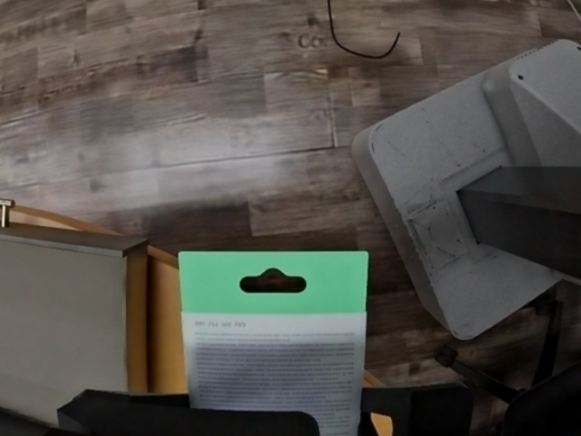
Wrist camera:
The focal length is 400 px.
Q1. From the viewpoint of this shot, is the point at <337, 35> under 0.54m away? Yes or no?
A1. No

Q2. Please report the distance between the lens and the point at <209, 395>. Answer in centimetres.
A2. Depth: 15.1cm.

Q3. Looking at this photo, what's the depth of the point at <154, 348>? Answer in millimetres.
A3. I'd estimate 253mm.

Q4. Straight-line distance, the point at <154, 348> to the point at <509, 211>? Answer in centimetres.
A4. They're about 54.4cm apart.

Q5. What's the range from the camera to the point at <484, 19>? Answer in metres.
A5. The point at <484, 19> sits about 0.943m away.

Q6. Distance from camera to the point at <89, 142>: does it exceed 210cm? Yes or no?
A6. No

